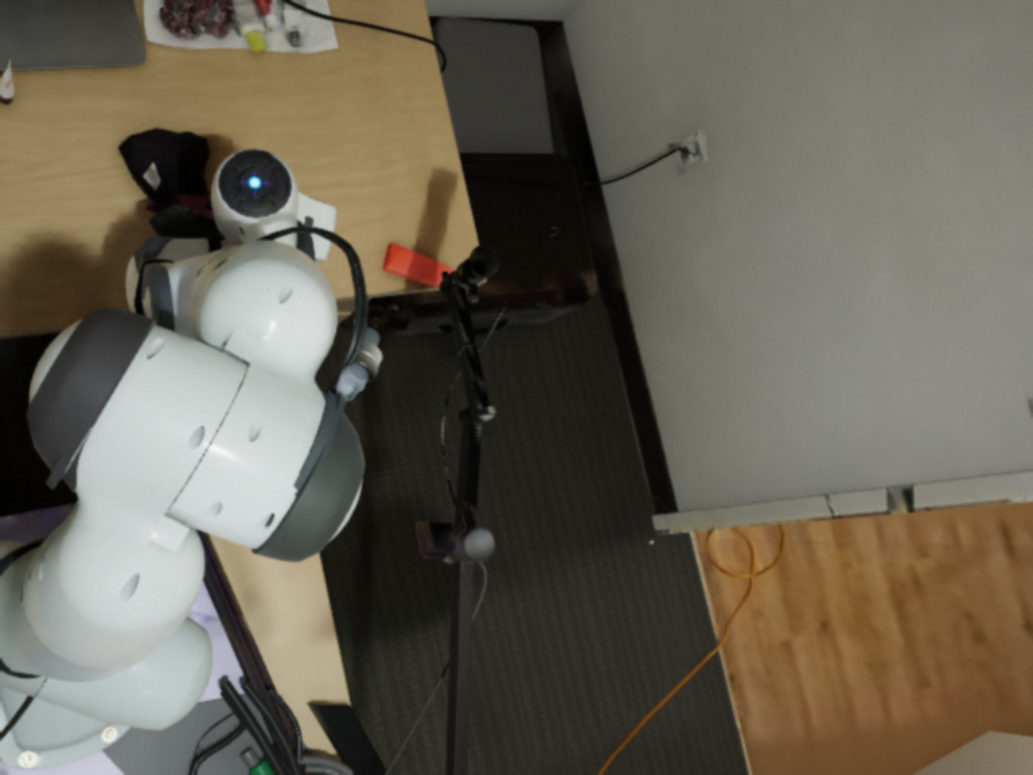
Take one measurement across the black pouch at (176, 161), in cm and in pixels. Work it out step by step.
Physical span ≈ 10.9 cm
Edge pixels: (130, 173), (209, 153)
Span in the image = sqrt((209 - 130)^2 + (173 - 153)^2) = 81 px
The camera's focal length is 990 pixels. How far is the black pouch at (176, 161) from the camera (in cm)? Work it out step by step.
Distance = focal length * physical span / span in the image = 990 * 10.9 / 81 = 133.2 cm
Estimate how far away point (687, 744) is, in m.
2.465
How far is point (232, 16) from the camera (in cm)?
142.1
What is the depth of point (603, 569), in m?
2.443
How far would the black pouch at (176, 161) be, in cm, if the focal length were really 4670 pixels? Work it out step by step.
Distance = focal length * physical span / span in the image = 4670 * 10.9 / 81 = 628.4 cm
